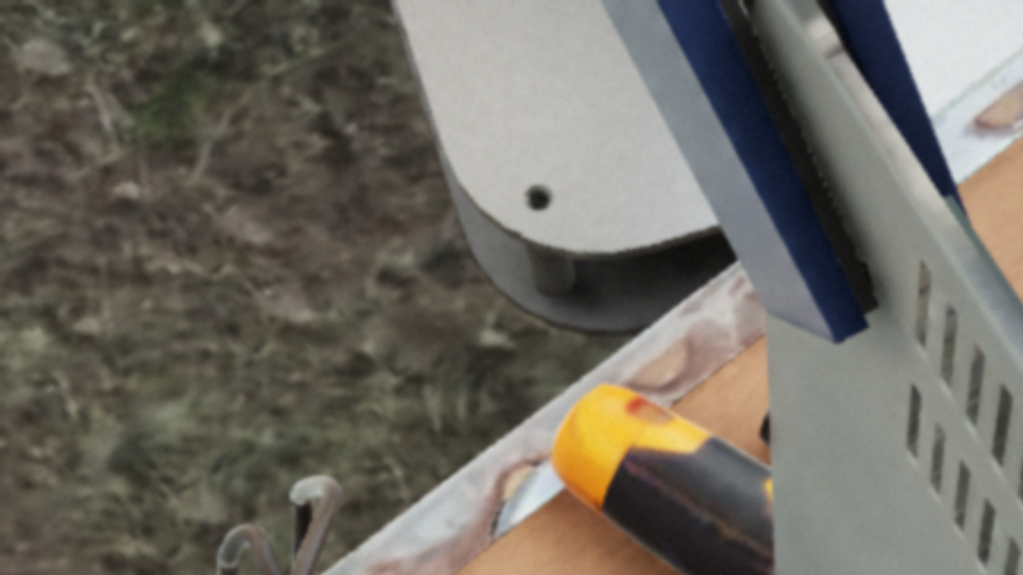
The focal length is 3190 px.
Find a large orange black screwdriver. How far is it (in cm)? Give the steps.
Position in the image: (700, 510)
Edge pixels: (652, 554), (721, 439)
Size in the image = sqrt((721 - 652)**2 + (554 - 439)**2) = 134 px
True size ~ 2.8 cm
Distance from the camera = focal length * true size / size in the image = 3190 * 2.8 / 134 = 66.7 cm
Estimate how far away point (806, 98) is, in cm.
31.0
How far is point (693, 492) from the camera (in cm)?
65.3
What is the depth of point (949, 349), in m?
0.312
